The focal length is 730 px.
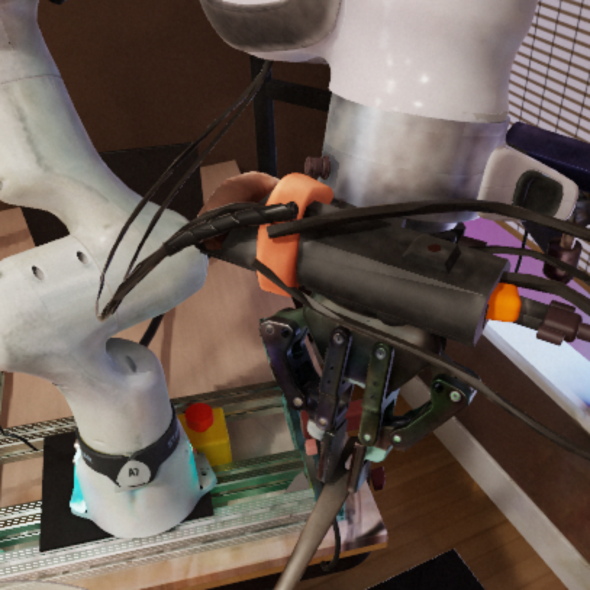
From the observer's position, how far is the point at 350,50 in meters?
0.339

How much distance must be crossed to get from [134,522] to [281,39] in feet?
2.256

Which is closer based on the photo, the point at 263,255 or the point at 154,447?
the point at 263,255

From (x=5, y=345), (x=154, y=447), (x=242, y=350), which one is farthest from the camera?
(x=242, y=350)

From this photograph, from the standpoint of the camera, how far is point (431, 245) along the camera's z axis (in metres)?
0.290

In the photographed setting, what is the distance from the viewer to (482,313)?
274 mm

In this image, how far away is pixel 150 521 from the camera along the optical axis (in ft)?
2.904

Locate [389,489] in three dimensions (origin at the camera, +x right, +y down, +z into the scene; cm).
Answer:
(25.6, 52.7, 191.9)

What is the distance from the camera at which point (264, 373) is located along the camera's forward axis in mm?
1200

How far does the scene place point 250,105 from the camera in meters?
1.804

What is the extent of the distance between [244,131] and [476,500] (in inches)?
44.22

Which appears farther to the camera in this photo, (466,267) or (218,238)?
(218,238)

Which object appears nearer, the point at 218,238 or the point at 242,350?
the point at 218,238

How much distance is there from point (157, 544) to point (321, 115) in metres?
1.291

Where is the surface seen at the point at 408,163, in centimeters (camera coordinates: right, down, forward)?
(5.1, -5.8, 33.0)

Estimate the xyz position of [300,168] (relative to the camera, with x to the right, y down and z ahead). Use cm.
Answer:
(1.8, -32.9, 195.8)

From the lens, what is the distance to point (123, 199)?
0.732 meters

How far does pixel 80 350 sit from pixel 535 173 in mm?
500

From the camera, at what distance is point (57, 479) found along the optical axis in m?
0.976

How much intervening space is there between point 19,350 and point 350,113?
0.461 metres

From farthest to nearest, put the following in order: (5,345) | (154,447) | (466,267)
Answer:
(154,447), (5,345), (466,267)

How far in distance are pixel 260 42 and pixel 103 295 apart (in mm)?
397

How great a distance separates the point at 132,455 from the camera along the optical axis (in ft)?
2.716
